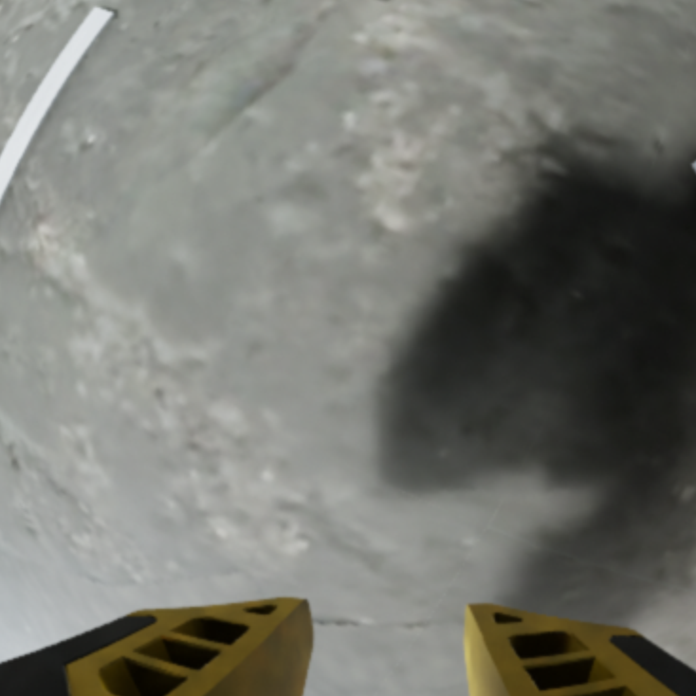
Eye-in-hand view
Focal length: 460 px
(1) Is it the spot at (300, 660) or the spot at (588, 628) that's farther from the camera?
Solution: spot at (300, 660)
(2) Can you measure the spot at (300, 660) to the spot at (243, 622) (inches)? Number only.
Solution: 0.8
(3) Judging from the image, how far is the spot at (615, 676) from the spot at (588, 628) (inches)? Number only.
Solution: 0.7
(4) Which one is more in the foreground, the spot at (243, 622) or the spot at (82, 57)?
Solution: spot at (243, 622)
